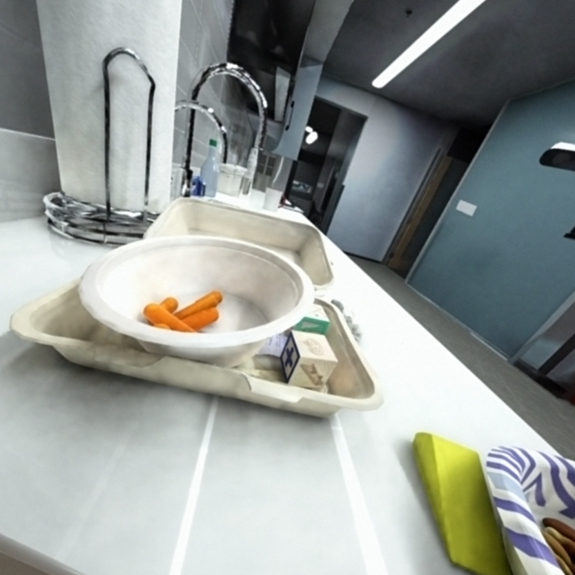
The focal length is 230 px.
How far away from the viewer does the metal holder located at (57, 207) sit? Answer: Roughly 10.4 inches
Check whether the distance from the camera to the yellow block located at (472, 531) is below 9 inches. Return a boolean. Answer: True
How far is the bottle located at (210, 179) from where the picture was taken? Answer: Roughly 39.1 inches
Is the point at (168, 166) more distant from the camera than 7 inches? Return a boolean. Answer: True
